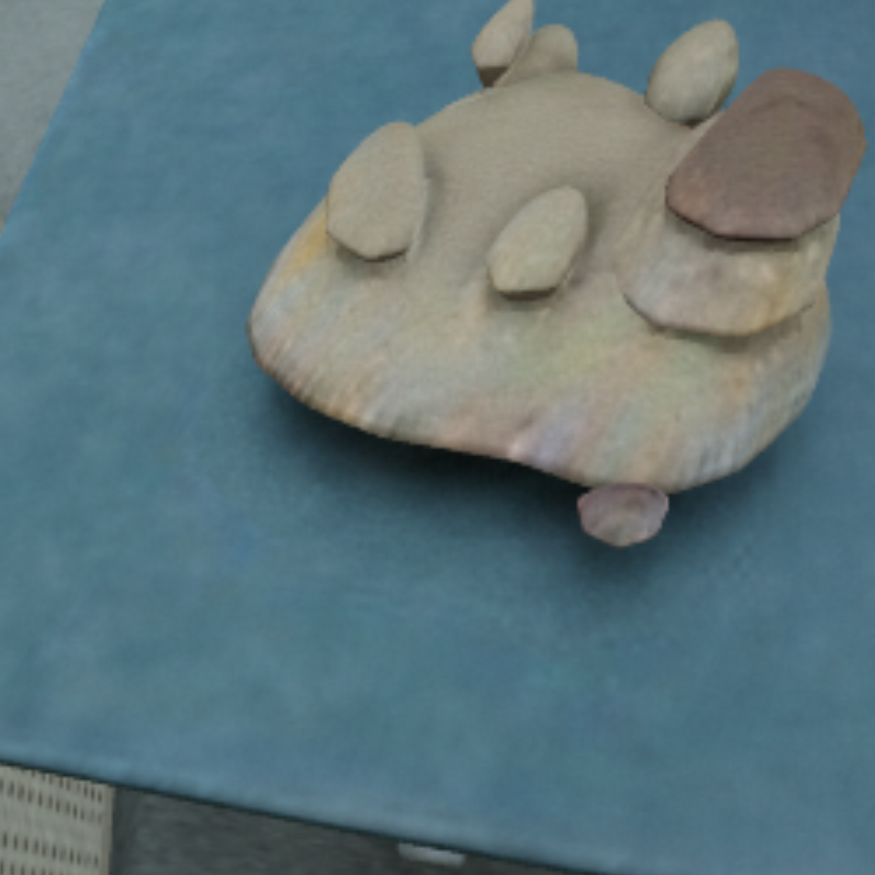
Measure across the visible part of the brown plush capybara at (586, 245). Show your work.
True span ~ 19.3 cm
Edge pixels: (362, 143), (825, 355)
Span in the image = sqrt((825 - 362)**2 + (355 - 143)**2) = 509 px
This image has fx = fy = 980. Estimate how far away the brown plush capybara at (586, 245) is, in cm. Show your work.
Distance = focal length * true span / span in the image = 980 * 19.3 / 509 = 37.2 cm
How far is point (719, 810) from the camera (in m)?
0.35
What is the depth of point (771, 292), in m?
0.34
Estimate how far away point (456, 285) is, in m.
0.38
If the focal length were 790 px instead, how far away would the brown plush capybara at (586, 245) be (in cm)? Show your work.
Distance = focal length * true span / span in the image = 790 * 19.3 / 509 = 30.0 cm
